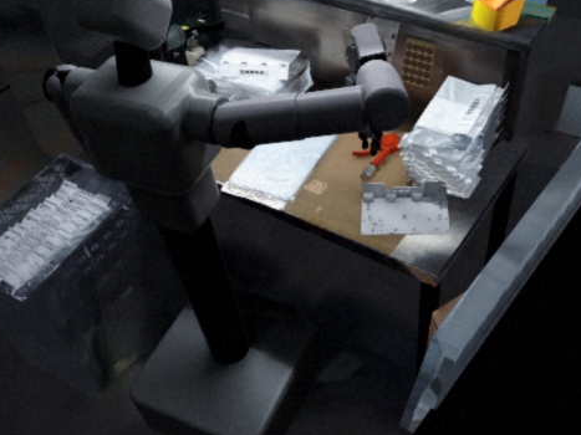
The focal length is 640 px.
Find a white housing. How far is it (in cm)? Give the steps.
Location: (433, 216)
Edges: (362, 208), (447, 208)
Apparent span = 447 − 362 = 85 px
Actual span ≈ 21.8 cm
Depth = focal length × actual span ÷ apparent span = 640 × 21.8 ÷ 85 = 164.1 cm
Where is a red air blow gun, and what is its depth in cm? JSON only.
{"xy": [387, 149], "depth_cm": 180.1}
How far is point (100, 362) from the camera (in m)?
2.265
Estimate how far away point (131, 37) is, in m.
1.209
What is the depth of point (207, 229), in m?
1.608
